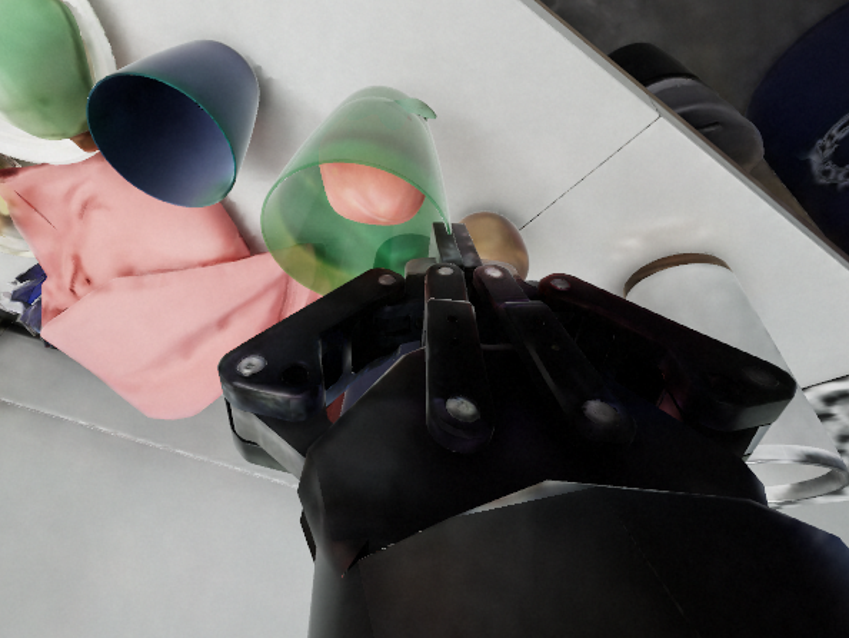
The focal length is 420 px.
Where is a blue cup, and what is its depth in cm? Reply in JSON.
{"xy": [172, 145], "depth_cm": 26.7}
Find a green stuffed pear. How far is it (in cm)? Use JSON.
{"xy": [45, 53], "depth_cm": 21.8}
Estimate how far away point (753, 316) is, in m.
0.286
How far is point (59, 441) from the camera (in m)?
0.541
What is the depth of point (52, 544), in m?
0.489
